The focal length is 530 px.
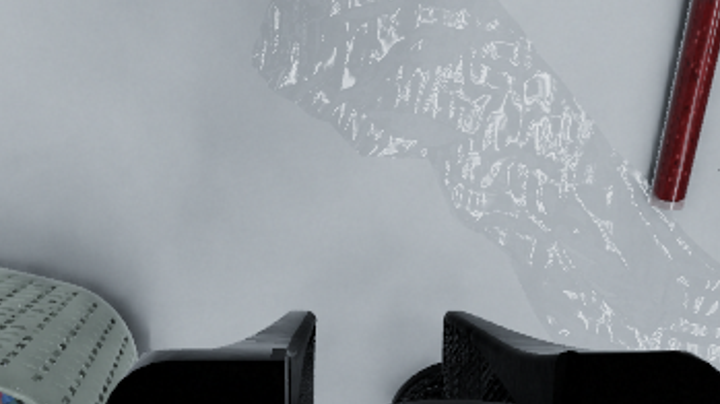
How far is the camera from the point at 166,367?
6.7 cm

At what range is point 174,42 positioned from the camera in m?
0.234

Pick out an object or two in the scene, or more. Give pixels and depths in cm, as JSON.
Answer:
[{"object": "red glitter glue tube", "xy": [677, 170], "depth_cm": 24.5}]

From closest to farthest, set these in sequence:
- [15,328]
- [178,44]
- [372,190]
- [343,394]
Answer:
1. [15,328]
2. [178,44]
3. [372,190]
4. [343,394]

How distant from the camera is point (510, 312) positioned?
0.282m

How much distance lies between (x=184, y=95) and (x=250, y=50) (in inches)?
1.49

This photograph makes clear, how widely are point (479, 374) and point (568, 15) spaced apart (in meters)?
0.183

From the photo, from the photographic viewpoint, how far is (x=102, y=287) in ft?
0.888

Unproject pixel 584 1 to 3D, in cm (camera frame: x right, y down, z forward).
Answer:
(9.7, -8.7, 23.5)

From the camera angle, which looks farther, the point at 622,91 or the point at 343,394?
the point at 343,394

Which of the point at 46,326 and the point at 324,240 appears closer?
the point at 46,326

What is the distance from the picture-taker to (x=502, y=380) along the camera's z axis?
0.318 ft

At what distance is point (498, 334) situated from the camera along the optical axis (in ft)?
0.364

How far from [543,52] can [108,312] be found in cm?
23.9

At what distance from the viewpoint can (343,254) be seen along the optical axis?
0.882 feet

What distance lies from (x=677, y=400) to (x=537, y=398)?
0.059ft

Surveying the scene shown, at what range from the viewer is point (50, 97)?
0.788 ft

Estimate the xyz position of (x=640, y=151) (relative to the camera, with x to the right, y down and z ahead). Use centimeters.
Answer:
(13.1, -2.4, 25.7)
